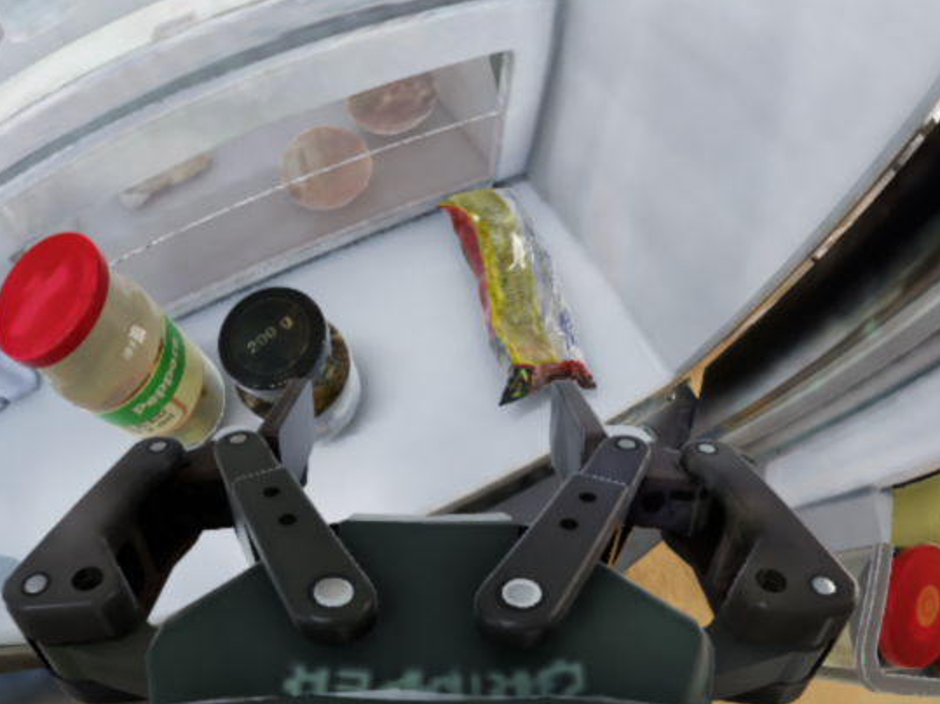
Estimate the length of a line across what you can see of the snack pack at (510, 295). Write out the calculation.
True span ~ 5.3 cm
Endpoints: (481, 305), (557, 281)
Span in the image = sqrt((557 - 481)**2 + (305 - 281)**2) = 80 px
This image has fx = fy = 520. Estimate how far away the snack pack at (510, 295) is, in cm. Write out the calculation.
Depth = focal length * true span / span in the image = 520 * 5.3 / 80 = 34.5 cm
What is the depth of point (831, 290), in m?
0.21
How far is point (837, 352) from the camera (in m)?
0.19
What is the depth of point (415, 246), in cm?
38.5
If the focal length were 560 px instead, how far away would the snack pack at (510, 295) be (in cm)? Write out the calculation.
Depth = focal length * true span / span in the image = 560 * 5.3 / 80 = 37.1 cm
